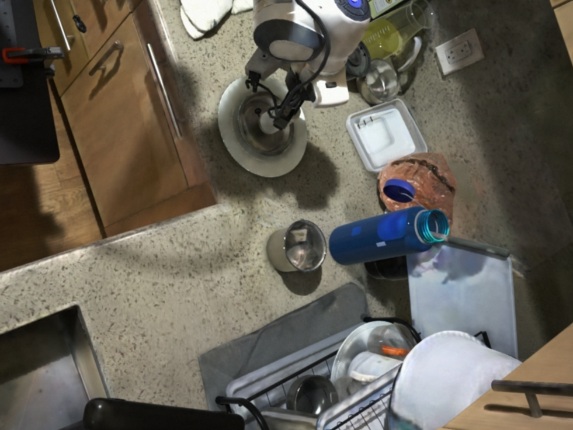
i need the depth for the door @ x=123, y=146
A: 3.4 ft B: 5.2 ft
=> B: 5.2 ft
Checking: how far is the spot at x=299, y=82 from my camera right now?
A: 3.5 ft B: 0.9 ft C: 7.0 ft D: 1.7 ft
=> A: 3.5 ft
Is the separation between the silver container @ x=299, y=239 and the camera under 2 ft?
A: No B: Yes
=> A: No
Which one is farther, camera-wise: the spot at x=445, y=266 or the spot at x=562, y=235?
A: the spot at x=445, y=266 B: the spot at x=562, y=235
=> B: the spot at x=562, y=235
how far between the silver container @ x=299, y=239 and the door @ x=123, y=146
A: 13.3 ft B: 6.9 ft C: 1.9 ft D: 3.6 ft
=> C: 1.9 ft
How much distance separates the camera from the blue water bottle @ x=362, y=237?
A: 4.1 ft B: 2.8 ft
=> A: 4.1 ft
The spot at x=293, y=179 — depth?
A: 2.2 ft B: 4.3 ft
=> B: 4.3 ft
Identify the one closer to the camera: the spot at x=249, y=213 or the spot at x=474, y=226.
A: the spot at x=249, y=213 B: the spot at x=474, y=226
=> A: the spot at x=249, y=213
